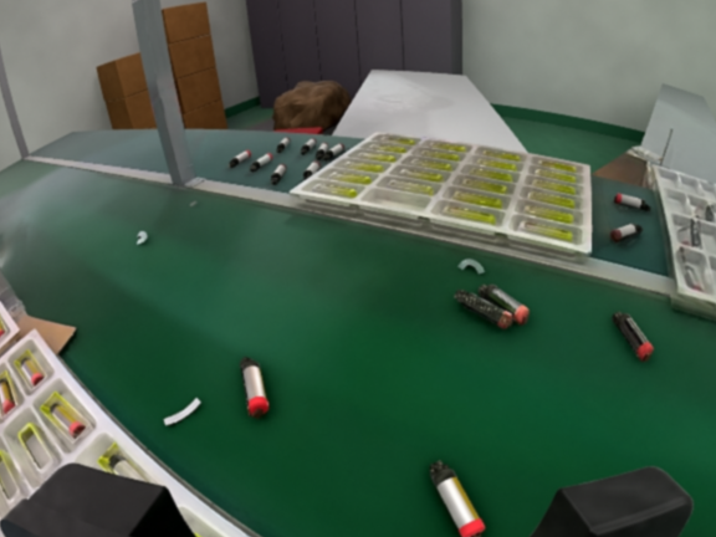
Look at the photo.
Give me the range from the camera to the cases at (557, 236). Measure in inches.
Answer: 18.2 in
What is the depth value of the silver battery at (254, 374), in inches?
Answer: 13.5 in
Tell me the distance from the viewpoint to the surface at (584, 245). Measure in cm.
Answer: 43.9 cm
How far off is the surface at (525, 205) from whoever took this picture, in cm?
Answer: 54.6 cm
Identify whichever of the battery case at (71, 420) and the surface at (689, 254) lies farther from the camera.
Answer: the surface at (689, 254)
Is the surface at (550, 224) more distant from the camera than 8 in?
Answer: yes
